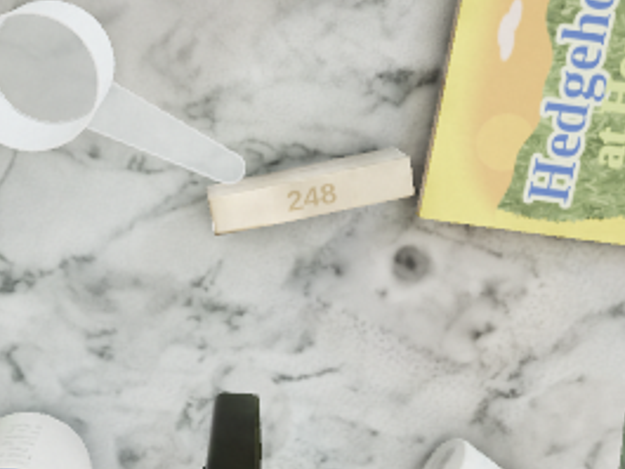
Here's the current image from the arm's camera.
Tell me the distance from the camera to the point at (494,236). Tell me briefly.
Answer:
About 411 millimetres.
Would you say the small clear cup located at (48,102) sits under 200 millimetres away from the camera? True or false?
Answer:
false
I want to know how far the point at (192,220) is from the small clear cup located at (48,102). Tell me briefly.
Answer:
Straight line: 72 millimetres.
